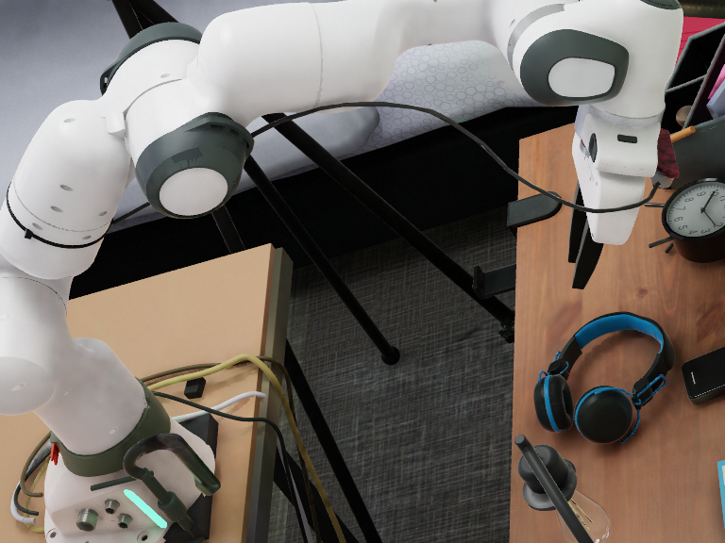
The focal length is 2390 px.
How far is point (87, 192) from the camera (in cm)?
239.6
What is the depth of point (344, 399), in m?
3.956
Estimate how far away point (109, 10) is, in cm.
409.4
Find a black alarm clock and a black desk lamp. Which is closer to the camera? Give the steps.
Black alarm clock: pixel (701, 235), depth ~ 266.1 cm
Black desk lamp: pixel (553, 471), depth ~ 210.0 cm
Depths: 210.0 < 266.1
Closer to the camera: black desk lamp
